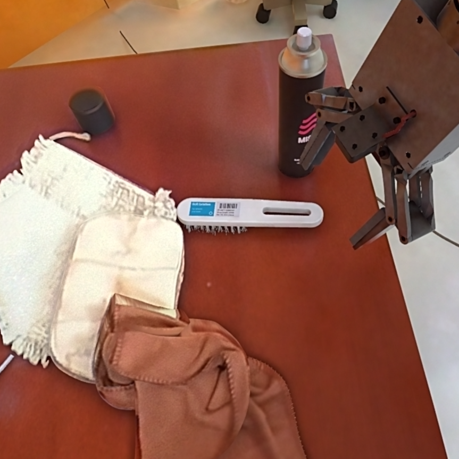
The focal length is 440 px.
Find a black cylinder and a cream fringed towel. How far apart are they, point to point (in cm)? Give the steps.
Black cylinder: pixel (97, 110), depth ≈ 61.3 cm
Cream fringed towel: pixel (26, 284), depth ≈ 51.0 cm
Offset in the image plane ≈ 23.7 cm
Depth offset = 61.3 − 51.0 = 10.3 cm
Straight-line distance = √(offset in the image plane² + depth offset²) = √(23.7² + 10.3²) = 25.8 cm
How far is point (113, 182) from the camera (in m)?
0.579
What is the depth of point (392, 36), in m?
0.279
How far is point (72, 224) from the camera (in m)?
0.544
